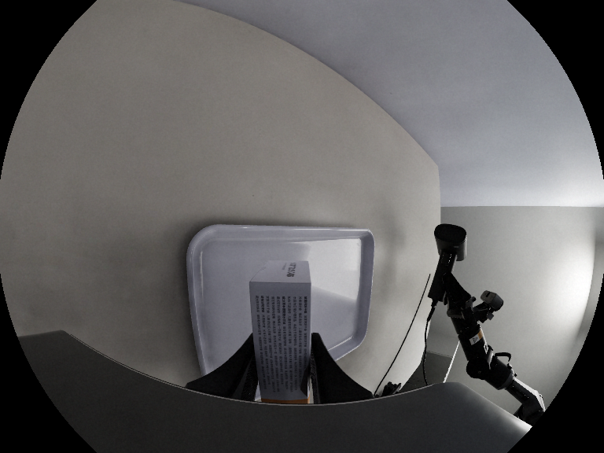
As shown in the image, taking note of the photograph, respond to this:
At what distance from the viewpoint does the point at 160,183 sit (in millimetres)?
140

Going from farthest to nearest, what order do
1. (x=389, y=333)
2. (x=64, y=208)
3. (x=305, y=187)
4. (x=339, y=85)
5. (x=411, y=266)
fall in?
(x=411, y=266), (x=389, y=333), (x=339, y=85), (x=305, y=187), (x=64, y=208)

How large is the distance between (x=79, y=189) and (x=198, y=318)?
14.3cm

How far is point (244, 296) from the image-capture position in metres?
0.186

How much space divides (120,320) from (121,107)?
174mm

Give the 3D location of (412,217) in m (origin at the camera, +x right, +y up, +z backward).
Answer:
(0.272, 0.022, -0.469)

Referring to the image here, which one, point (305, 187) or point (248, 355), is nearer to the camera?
point (248, 355)

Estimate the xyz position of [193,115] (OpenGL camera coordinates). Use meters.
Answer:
(-0.096, 0.099, -0.152)

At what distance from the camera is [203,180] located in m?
0.164

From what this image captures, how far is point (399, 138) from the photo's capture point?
1.402 feet

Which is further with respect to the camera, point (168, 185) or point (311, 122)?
point (311, 122)

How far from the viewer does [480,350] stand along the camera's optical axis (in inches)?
10.69

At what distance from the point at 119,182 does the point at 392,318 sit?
0.520 m

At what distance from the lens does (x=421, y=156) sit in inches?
21.22

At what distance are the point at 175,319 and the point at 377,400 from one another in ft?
0.605

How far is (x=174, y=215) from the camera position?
14.9 cm

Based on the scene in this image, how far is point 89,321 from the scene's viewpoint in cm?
9.3
